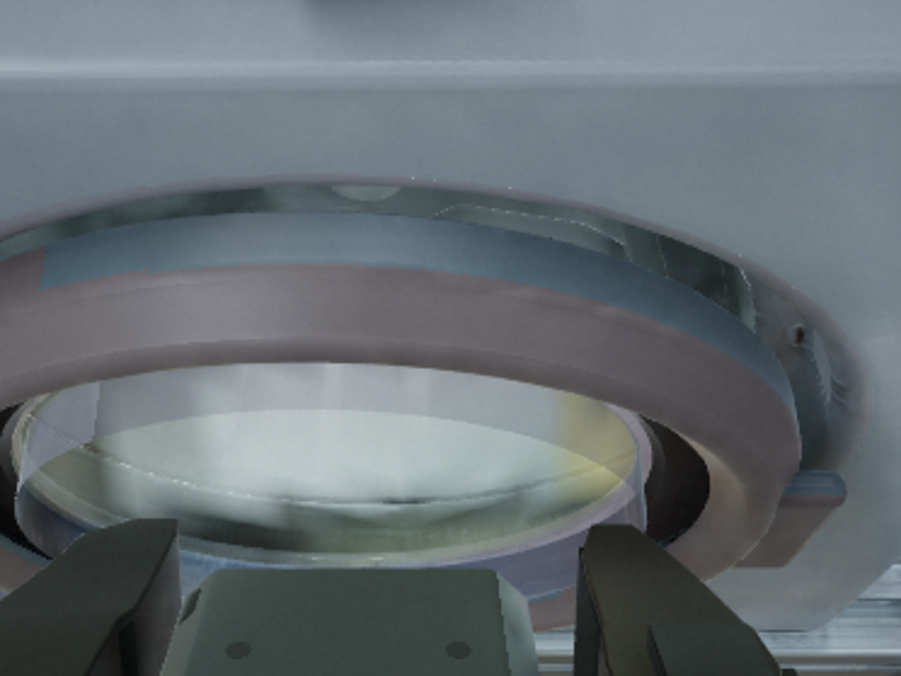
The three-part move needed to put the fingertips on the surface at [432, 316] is 10 mm right, 16 mm up and 64 mm forward.
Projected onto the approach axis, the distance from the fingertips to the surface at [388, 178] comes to 65 mm.
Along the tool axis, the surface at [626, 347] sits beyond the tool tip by 75 mm.
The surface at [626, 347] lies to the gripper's right.
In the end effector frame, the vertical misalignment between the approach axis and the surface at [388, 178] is 42 mm up.
